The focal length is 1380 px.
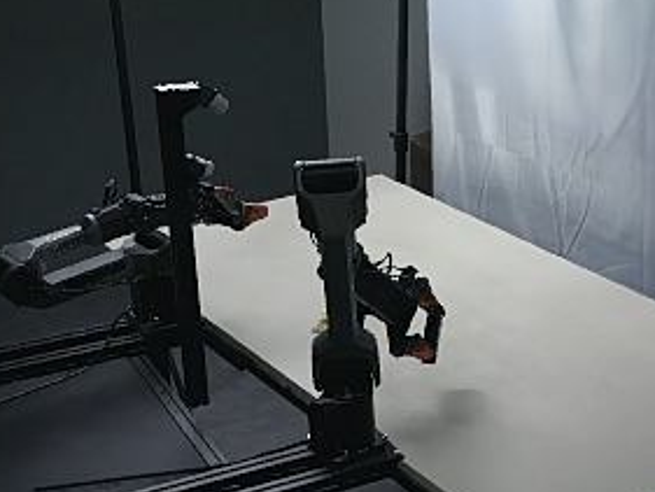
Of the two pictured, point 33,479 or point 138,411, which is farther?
point 138,411

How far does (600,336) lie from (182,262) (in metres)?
0.75

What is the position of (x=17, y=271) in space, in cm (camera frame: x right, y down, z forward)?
(-49.4, 4.2, 224.5)

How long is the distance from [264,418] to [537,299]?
4.449ft

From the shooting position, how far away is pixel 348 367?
77.34 inches

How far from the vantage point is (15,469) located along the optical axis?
2.11m

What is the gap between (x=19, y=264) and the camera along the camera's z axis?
2.25 metres

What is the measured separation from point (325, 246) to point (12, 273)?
2.075 ft

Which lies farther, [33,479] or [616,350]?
[616,350]

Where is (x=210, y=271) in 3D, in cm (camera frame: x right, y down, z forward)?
(-22.9, 5.1, 274.2)

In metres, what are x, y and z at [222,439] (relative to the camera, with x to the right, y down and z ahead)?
(-0.275, 0.508, 3.629)

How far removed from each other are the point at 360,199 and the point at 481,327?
0.66 meters

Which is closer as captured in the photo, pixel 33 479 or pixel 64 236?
pixel 33 479

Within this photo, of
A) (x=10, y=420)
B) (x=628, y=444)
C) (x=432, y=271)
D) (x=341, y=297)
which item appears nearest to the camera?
(x=341, y=297)

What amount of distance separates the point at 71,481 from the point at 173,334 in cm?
46.0

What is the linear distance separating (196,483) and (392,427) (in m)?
0.32

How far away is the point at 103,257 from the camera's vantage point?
2.40 metres

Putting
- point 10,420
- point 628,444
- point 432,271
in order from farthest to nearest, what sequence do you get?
1. point 432,271
2. point 10,420
3. point 628,444

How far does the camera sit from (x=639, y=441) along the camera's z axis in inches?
80.42

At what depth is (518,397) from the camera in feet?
7.19

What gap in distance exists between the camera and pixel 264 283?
2.67m

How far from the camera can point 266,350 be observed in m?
2.40

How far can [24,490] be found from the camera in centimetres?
205.4
